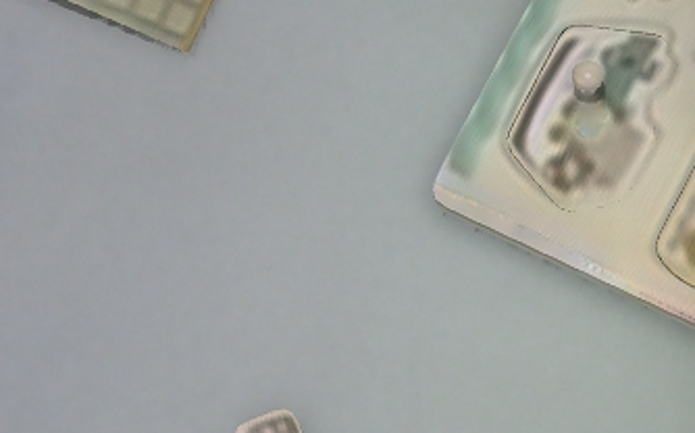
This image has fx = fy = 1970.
The picture puts the point at [525, 182] at a depth of sixty centimetres.
A string stretched from the point at [564, 19] to the point at [519, 205] would measure six centimetres.
Relative to the camera, the point at [662, 159] sits at a depth of sixty centimetres.
Along the camera's viewing axis, the point at [577, 90] is sixty-one centimetres out.
